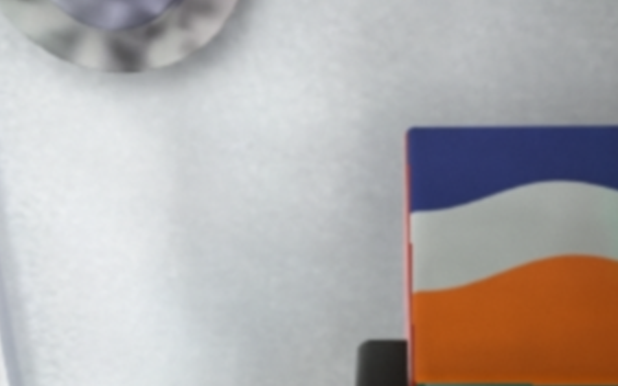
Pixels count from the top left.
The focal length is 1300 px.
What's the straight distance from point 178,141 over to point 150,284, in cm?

around 3.2 cm

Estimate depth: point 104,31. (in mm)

around 212 mm

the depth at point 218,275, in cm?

around 24.7 cm

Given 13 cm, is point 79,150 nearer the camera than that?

nope

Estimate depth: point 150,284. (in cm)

around 24.9 cm

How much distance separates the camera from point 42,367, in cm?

around 26.1 cm

